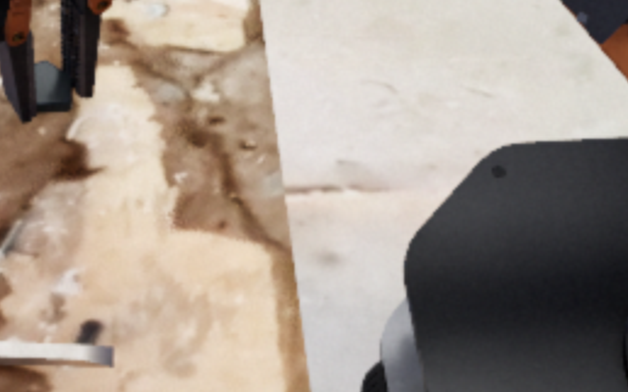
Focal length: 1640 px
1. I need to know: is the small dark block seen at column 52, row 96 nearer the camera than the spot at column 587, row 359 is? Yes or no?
Yes
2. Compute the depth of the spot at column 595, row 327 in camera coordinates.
1.37 m or so.
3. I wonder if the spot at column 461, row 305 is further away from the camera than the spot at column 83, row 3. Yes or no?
Yes
